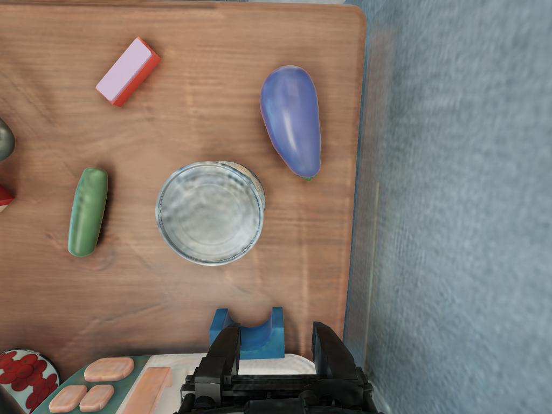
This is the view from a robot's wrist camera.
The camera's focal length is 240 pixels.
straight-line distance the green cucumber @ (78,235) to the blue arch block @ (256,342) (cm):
16.4
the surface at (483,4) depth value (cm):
13.0
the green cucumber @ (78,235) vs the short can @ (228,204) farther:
green cucumber
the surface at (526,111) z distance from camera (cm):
11.7
